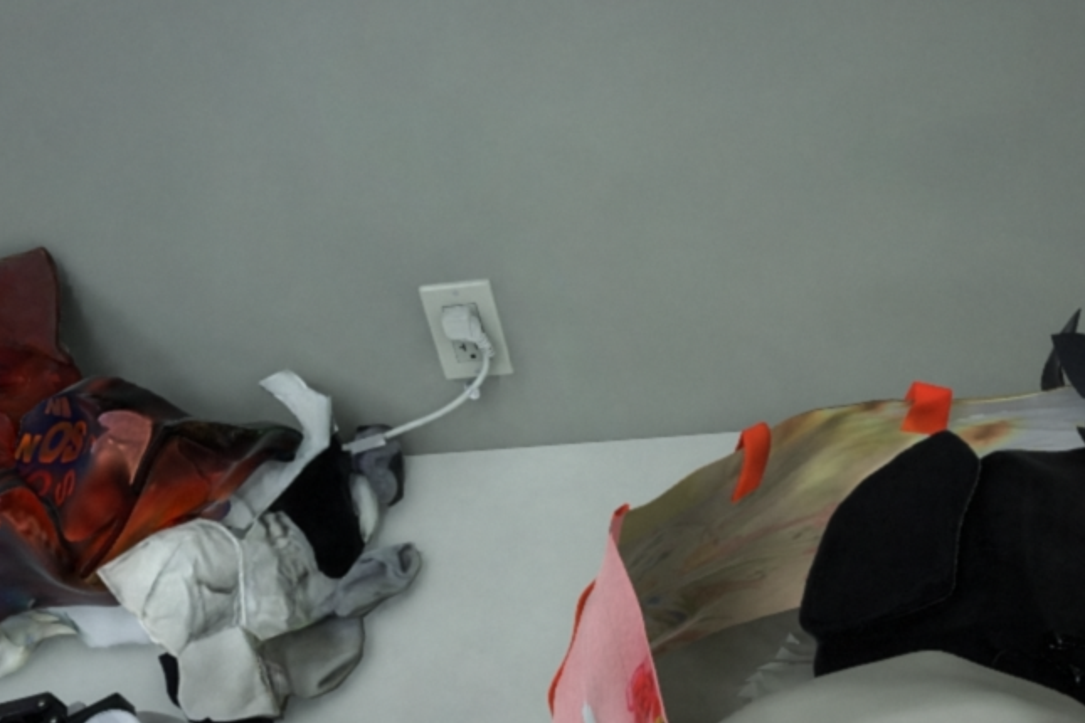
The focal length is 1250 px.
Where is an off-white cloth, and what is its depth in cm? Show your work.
Location: (232, 666)
Opposite edges: (228, 625), (231, 721)
Apparent size = sqrt((231 - 228)^2 + (721 - 625)^2) = 96 px
Physical size ≈ 8.2 cm
Distance = focal length * physical size / apparent size = 1250 * 8.2 / 96 = 106.8 cm
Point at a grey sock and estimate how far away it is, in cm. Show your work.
Location: (338, 639)
Opposite edges: (266, 674), (363, 648)
Apparent size = sqrt((363 - 266)^2 + (674 - 648)^2) = 100 px
Physical size ≈ 9.1 cm
Distance = focal length * physical size / apparent size = 1250 * 9.1 / 100 = 113.8 cm
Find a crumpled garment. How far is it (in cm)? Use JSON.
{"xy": [298, 585], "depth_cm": 116.8}
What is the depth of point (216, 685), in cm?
109.2
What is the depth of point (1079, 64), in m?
0.96
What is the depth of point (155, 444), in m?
1.05
